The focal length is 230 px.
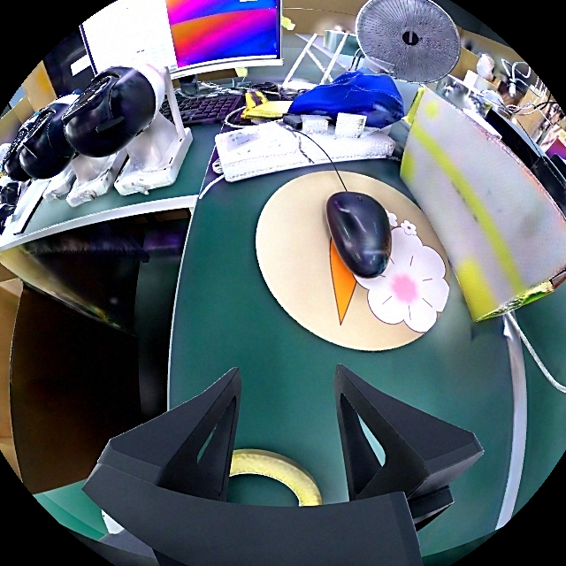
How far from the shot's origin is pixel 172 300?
0.955 m

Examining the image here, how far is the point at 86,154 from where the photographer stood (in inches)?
5.75

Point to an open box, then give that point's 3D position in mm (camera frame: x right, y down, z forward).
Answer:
(480, 236), at (198, -46, 162)

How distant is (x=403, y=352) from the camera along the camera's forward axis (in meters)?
0.181

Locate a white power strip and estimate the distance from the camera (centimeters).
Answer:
[242,158], 23.6 centimeters

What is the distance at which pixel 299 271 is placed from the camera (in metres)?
0.210

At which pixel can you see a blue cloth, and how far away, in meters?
[389, 104], 0.217 meters

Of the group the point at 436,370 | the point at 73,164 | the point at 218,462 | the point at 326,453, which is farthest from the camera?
the point at 73,164

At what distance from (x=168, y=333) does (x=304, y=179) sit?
894mm

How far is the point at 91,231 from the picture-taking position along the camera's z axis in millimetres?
681

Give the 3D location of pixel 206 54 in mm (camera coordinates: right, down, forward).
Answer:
(-169, -506, 296)

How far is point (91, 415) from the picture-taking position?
1.476ft

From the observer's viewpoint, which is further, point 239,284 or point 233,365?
point 239,284

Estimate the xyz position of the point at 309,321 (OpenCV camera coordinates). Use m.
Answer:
(0.023, 0.033, 0.191)

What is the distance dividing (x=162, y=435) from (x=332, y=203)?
23.3 cm

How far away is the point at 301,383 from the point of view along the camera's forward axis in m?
0.172

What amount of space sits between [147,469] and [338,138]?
1.137ft

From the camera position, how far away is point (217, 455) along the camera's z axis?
74mm

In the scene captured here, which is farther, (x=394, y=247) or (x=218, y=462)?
(x=394, y=247)

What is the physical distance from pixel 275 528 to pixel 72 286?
96.7 centimetres

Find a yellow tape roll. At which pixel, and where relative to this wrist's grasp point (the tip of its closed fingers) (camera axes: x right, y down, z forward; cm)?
[305, 480], offset (1.5, 10.2, 1.7)
